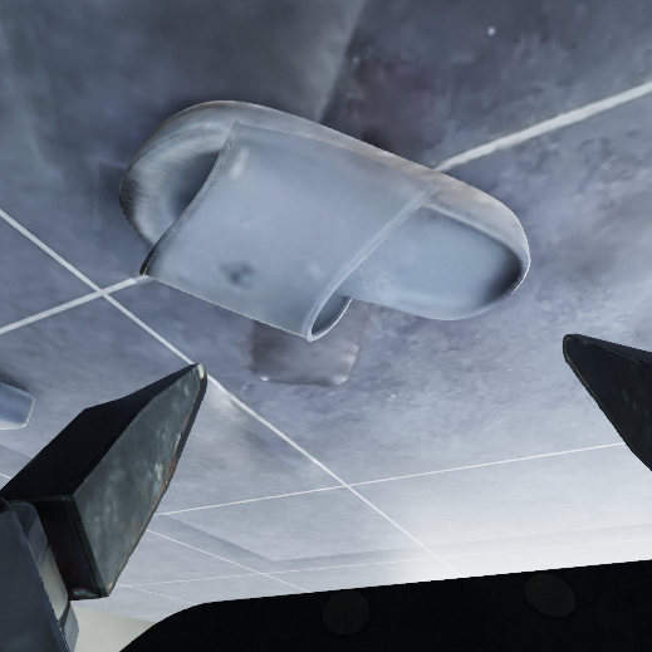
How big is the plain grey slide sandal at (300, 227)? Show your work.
Real size: about 22.6 cm
Edges: (130, 160), (497, 304)
Apparent size = sqrt((497 - 130)^2 + (304 - 160)^2) = 394 px
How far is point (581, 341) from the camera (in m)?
0.117
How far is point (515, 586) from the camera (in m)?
0.046
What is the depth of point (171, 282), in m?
0.227
